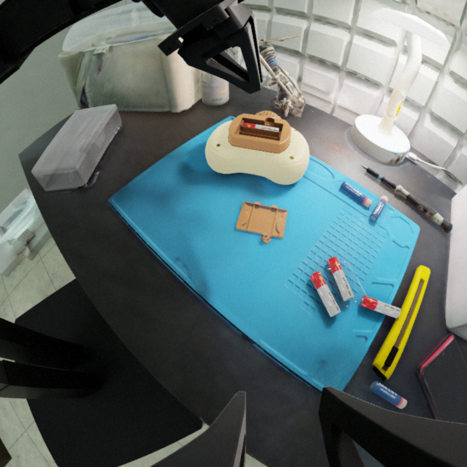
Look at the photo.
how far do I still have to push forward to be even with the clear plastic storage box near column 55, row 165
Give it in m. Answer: The clear plastic storage box near column 55, row 165: 0.177 metres.
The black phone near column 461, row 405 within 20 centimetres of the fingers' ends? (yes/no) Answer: No.
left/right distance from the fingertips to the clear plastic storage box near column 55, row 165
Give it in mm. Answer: From here, 268 millimetres to the left.
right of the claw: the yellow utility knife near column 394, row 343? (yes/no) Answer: Yes.
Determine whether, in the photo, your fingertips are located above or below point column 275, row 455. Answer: In the photo, the fingertips are above point column 275, row 455.
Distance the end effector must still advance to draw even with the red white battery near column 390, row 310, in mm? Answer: 122 millimetres forward.
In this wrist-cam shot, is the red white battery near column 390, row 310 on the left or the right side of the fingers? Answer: Right.
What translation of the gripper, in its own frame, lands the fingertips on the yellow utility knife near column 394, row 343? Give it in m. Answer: In the gripper frame, the offset from the fingertips to the yellow utility knife near column 394, row 343 is 0.121 metres to the right, 0.042 metres down and 0.105 metres forward.
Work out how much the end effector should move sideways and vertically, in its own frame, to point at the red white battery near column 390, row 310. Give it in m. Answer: Go 0.121 metres to the right and 0.014 metres down.
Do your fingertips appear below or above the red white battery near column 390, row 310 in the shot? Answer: The fingertips appear below the red white battery near column 390, row 310 in the shot.
